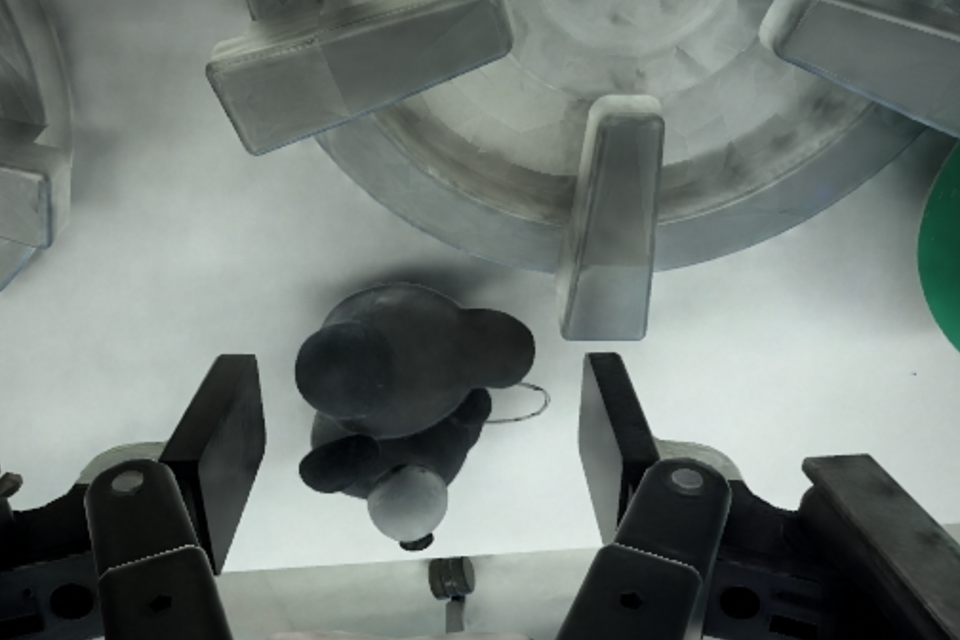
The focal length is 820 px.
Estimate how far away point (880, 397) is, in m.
0.212
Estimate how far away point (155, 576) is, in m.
0.091
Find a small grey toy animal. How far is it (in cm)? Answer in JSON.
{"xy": [391, 410], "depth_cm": 16.8}
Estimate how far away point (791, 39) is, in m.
0.128
